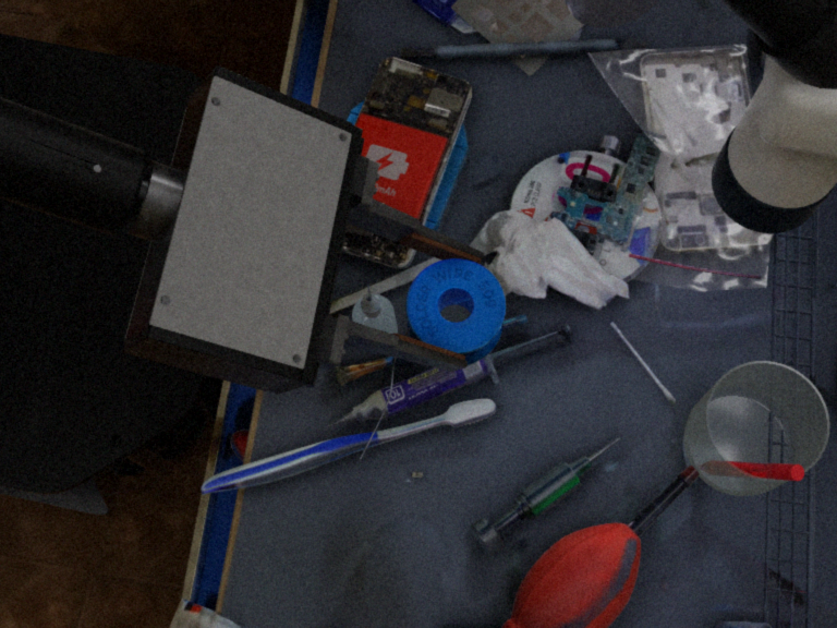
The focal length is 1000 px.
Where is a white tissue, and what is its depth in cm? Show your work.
Position in the image: (517, 244)
Endpoints: (545, 298), (557, 218)
Size in the image = √((557 − 545)² + (298 − 218)²) = 81 px
Real size ≈ 5.5 cm
Distance from the camera = focal length × real size / size in the image = 1000 × 5.5 / 81 = 67.9 cm
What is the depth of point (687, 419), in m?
0.661
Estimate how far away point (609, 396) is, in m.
0.667
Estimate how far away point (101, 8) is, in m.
1.618
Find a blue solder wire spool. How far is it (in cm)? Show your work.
Position in the image: (423, 302)
Endpoints: (410, 285), (502, 327)
Size in the image = √((502 − 410)² + (327 − 285)²) = 101 px
Real size ≈ 5.7 cm
Distance from the camera = focal length × real size / size in the image = 1000 × 5.7 / 101 = 56.4 cm
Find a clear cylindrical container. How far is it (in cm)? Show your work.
Position in the image: (727, 406)
Endpoints: (689, 462), (819, 393)
Size in the image = √((819 − 689)² + (462 − 393)²) = 147 px
Real size ≈ 9.1 cm
Distance from the camera = focal length × real size / size in the image = 1000 × 9.1 / 147 = 61.9 cm
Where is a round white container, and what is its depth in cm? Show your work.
Position in the image: (610, 170)
Endpoints: (512, 196), (626, 164)
Size in the image = √((626 − 512)² + (196 − 164)²) = 118 px
Real size ≈ 8.4 cm
Distance from the camera = focal length × real size / size in the image = 1000 × 8.4 / 118 = 71.2 cm
